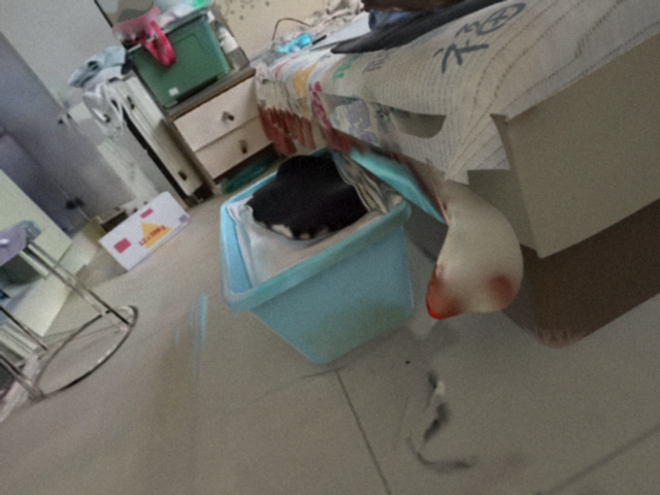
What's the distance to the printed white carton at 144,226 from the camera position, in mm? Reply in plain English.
The camera sees the printed white carton at 144,226 at a depth of 1627mm.

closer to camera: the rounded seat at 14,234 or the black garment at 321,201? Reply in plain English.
Of the black garment at 321,201 and the rounded seat at 14,234, the one nearer the lens is the black garment.

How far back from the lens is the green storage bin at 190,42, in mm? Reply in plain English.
In this image, the depth of the green storage bin at 190,42 is roughly 1761mm.

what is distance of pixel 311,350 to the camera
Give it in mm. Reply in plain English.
Pixel 311,350 lies at roughly 643mm from the camera.

